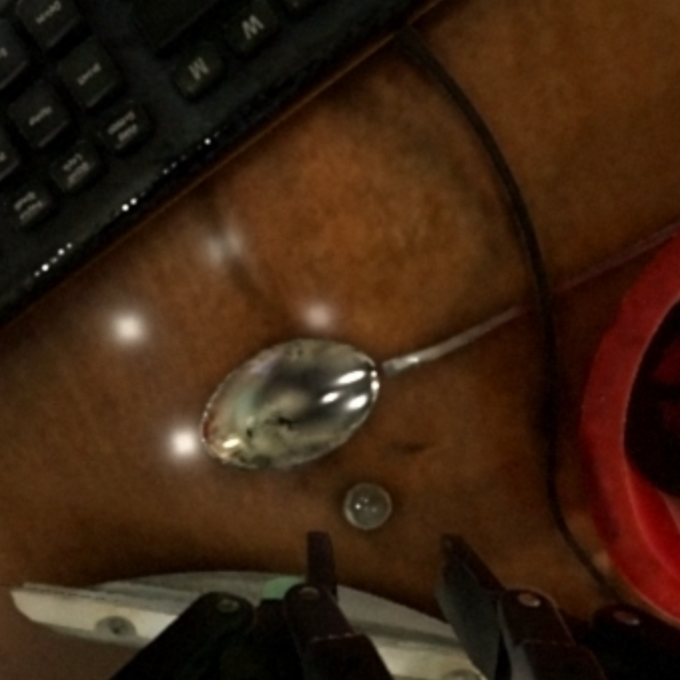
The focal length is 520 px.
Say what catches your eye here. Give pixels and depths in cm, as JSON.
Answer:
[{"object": "small glass bead", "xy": [368, 512], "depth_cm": 19.1}, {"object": "silver spoon", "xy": [291, 408], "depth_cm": 19.1}]

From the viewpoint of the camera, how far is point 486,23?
198 millimetres

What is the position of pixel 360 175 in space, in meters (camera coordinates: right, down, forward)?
(0.004, -0.053, 0.195)

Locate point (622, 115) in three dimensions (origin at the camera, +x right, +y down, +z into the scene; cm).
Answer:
(9.0, -6.9, 20.3)

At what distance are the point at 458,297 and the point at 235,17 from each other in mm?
111

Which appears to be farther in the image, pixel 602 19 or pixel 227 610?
pixel 602 19

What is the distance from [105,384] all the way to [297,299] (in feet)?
0.261

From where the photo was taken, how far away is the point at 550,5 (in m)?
0.200

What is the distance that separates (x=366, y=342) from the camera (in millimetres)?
197

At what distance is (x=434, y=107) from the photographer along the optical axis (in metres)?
0.197

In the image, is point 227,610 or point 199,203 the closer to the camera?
point 227,610

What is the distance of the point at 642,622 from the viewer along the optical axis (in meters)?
0.108

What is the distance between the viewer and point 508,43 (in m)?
0.199

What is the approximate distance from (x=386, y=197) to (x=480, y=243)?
3.7 centimetres

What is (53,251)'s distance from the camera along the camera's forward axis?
16.5cm

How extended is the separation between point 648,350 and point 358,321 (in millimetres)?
104

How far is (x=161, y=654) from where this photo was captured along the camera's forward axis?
83 millimetres
